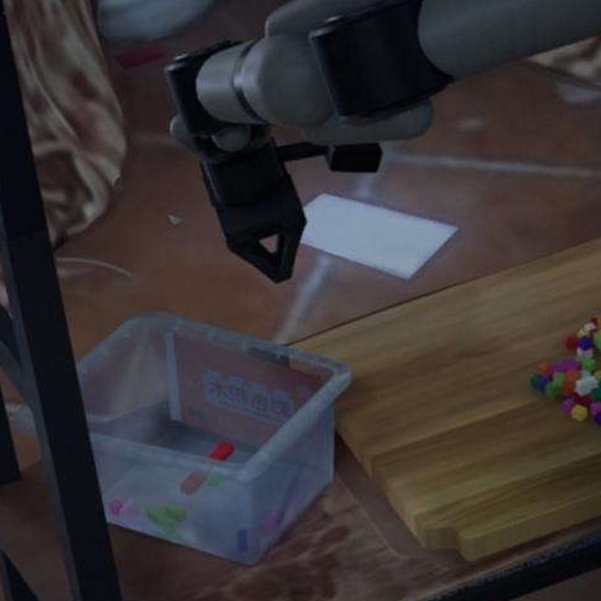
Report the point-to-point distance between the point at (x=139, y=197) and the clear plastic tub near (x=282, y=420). They're about 4.0ft apart.
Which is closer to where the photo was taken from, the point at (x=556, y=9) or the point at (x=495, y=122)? Closer: the point at (x=556, y=9)
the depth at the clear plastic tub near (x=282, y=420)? Approximately 7.6ft.
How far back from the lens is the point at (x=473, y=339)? About 7.9ft.
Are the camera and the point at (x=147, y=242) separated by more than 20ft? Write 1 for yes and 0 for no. 0
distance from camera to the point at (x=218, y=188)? 7.3ft from the camera.
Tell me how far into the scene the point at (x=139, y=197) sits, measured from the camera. I'd say 11.4ft.
